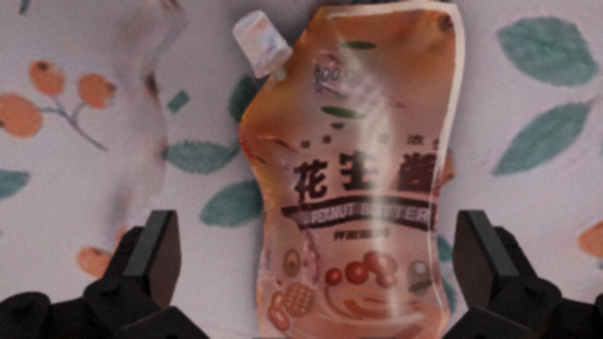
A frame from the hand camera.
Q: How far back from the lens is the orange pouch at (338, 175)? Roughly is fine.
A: 27 centimeters.
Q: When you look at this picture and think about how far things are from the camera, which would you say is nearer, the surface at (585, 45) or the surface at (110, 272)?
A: The surface at (110, 272).
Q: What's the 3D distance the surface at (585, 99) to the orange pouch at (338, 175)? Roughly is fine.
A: 12 centimeters.
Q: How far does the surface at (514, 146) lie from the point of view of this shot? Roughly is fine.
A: 29 centimeters.
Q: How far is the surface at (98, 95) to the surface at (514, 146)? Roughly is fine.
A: 19 centimeters.
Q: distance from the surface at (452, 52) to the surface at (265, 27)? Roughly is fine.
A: 8 centimeters.
